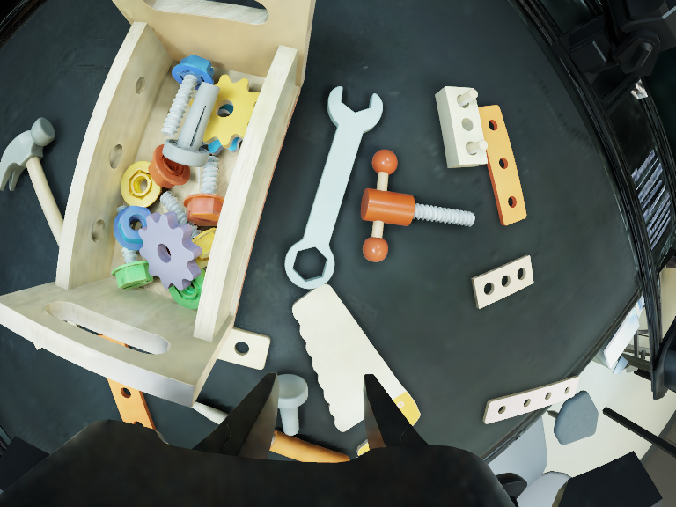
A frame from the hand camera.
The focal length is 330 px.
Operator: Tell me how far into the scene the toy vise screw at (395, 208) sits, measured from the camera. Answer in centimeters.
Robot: About 23.2 centimeters.
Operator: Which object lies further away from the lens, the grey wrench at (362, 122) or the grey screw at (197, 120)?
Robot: the grey wrench
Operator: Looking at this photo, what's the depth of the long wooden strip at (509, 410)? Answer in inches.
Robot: Looks like 11.6 inches.
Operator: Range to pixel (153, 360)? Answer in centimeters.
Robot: Maybe 12.8 centimeters.
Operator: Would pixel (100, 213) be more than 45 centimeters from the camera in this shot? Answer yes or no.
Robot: no
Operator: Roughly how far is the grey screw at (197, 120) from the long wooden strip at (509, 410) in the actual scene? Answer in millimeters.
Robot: Around 397 millimeters.
